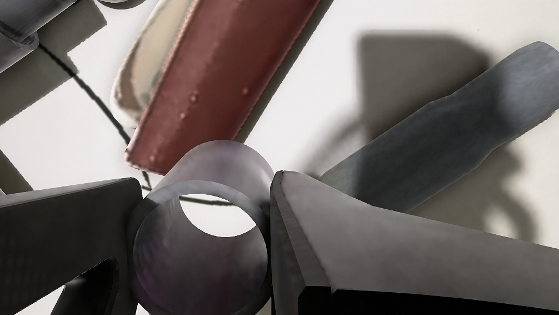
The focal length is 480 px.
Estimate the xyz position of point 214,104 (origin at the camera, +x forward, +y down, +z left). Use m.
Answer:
(0.149, -0.016, 0.020)

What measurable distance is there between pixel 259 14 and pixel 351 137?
0.053m

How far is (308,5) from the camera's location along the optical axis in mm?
146

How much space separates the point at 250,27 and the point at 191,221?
0.071 meters

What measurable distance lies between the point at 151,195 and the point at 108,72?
0.105 metres

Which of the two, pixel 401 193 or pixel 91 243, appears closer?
pixel 91 243

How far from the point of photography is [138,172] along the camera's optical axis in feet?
0.546

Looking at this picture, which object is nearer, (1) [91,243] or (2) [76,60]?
(1) [91,243]

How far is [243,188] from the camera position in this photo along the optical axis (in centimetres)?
6.9

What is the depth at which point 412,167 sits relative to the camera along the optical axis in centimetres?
14.4

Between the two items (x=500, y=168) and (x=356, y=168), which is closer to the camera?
(x=356, y=168)

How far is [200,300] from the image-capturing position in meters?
0.076

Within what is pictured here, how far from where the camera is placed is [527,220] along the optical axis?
0.176m

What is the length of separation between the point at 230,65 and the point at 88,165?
6.3cm

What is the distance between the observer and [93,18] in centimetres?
15.4

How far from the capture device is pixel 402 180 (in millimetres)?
144

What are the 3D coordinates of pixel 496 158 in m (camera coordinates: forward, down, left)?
(0.170, 0.000, -0.077)

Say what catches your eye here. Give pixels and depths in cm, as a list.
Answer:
- long gray pvc pipe (425, 144): 14.4 cm
